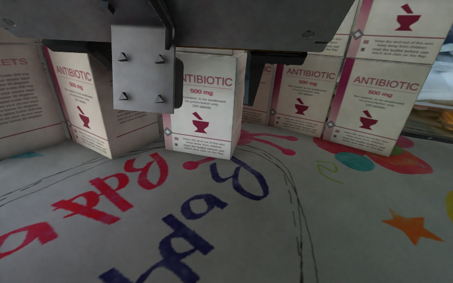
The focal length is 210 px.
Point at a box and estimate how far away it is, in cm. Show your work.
Location: (301, 107)
Opposite edges: (293, 131), (311, 54)
Size in pixels = sqrt((311 - 293)**2 + (131 - 54)**2) = 79 px
Real size ~ 9.3 cm
Distance = focal length * real size / size in pixels = 210 * 9.3 / 79 = 24.7 cm
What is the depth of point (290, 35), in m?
0.082
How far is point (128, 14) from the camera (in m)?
0.078
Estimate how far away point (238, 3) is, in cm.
7.1
